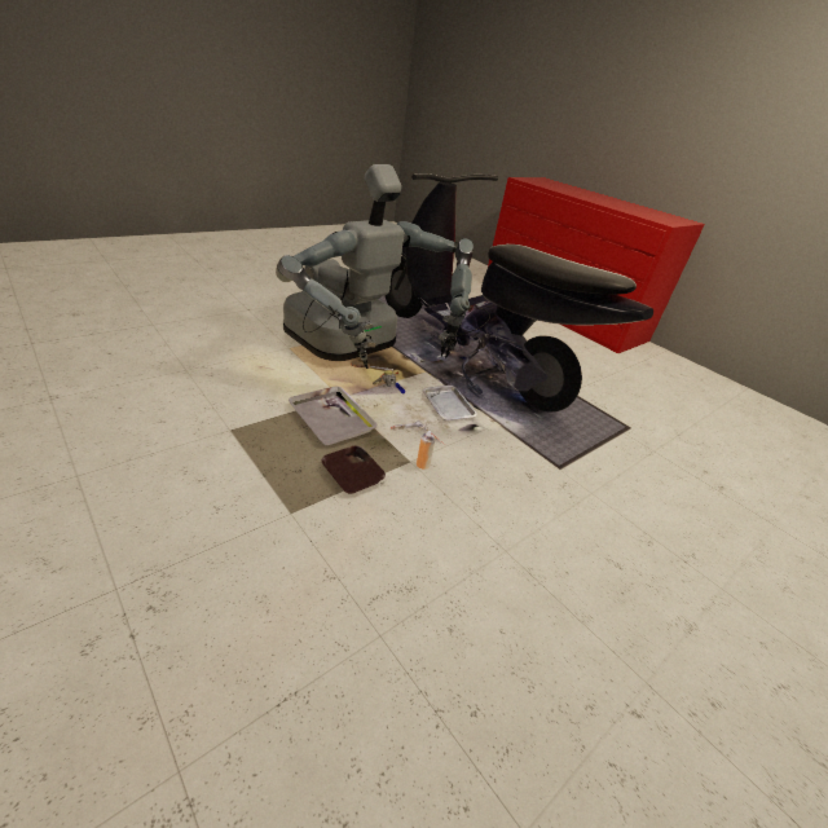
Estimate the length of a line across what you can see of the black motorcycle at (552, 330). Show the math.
Physical size ≈ 78.9 cm
Endpoints: (530, 405), (573, 261)
Apparent size = sqrt((573 - 530)^2 + (405 - 261)^2) = 150 px
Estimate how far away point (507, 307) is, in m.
2.502
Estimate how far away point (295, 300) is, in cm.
284.4
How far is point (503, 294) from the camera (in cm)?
248.3
